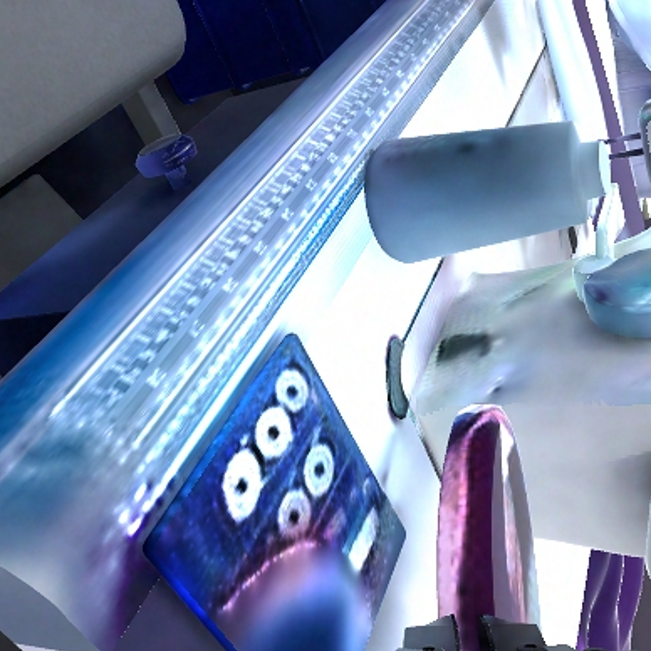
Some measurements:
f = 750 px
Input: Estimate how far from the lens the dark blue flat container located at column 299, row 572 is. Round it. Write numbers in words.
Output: twenty-nine centimetres
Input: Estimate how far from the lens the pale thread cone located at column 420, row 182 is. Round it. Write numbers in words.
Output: thirty-five centimetres
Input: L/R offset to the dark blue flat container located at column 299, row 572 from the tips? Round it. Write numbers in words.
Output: left: six centimetres
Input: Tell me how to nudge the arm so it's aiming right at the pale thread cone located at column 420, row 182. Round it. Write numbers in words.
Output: left: one centimetre / up: seventeen centimetres
